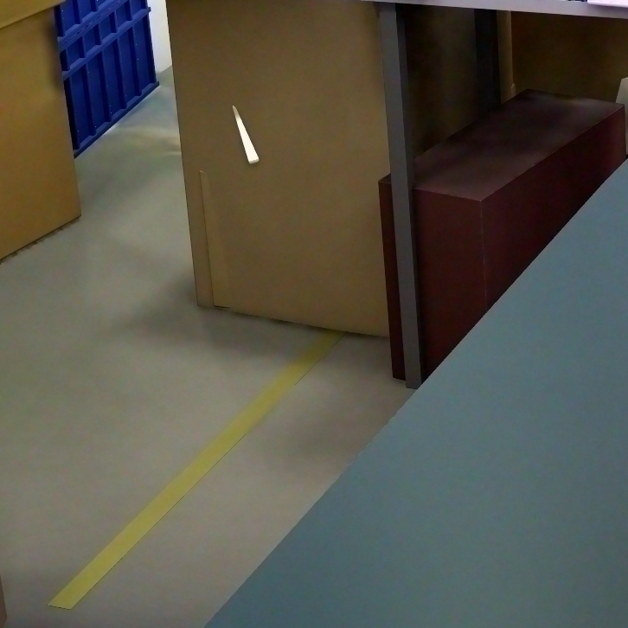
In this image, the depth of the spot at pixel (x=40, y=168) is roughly 15.5ft.
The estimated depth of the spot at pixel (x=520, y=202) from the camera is 13.0ft.
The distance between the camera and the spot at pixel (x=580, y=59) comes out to 15.9ft.
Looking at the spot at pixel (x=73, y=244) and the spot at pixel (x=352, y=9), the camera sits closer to the spot at pixel (x=352, y=9).
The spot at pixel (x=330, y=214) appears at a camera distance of 13.7ft.
